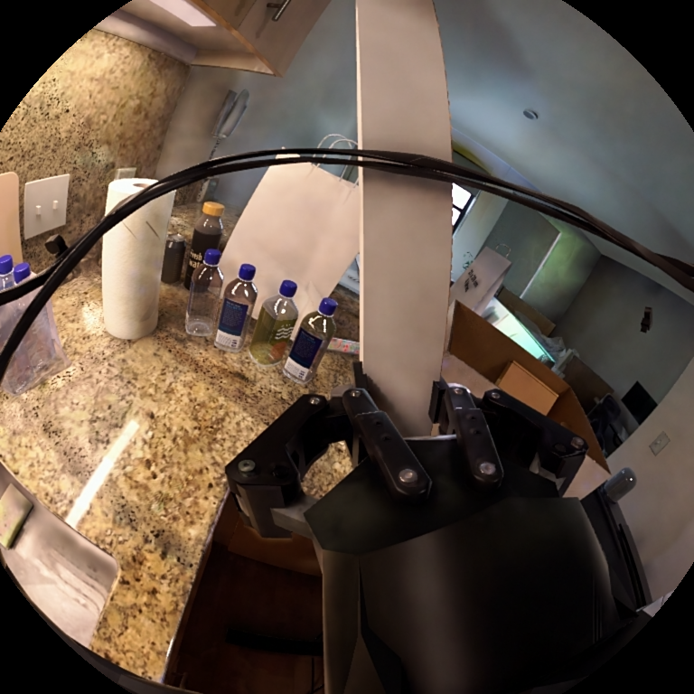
Tell me the depth offset from the spot at (341,517) to the cabinet door near (273,41). Answer in inches. Round it. Tell me briefly.
9 inches more distance.
Does the water bottle near (322,328) lie beyond 10 inches of the camera? Answer yes or no.
Yes
What distance is the spot at (454,448) from the camera at, in inches? Round it. Tell me briefly.
Estimated at 4 inches.
Is the gap between the camera and the spot at (112,485) smaller than 20 inches? Answer yes or no.
Yes
Which is farther away in this picture, the spot at (190,374) or the spot at (98,429)? Answer in a sentence.
The spot at (190,374) is deeper.
Give me the depth of the spot at (597,521). Answer in inches. Round it. Tell me briefly.
Depth: 27 inches.
How far off is the spot at (202,131) from whoever took this picture, in inches? Round it. Tell me briefly.
Maybe 26 inches.
